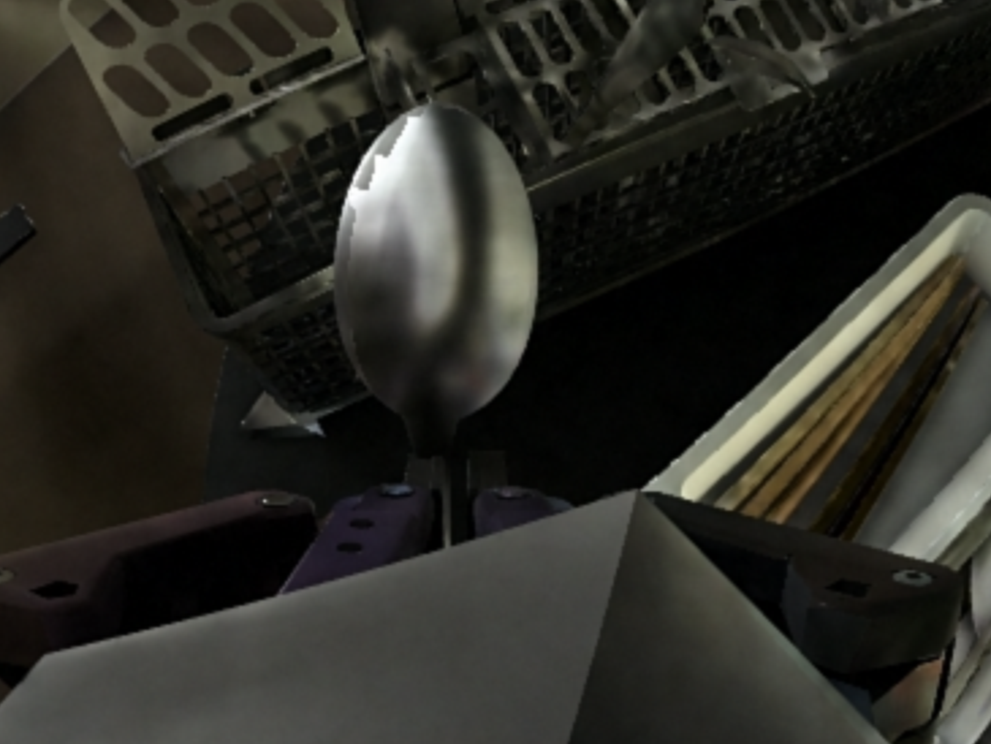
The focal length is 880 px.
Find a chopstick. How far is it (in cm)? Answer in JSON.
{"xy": [824, 517], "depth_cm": 35.2}
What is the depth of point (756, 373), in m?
0.391
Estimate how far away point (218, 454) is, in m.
0.405
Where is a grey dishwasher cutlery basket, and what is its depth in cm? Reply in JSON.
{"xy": [386, 58], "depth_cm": 29.7}
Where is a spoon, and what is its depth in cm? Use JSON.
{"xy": [414, 264], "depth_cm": 15.5}
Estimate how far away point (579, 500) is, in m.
0.379
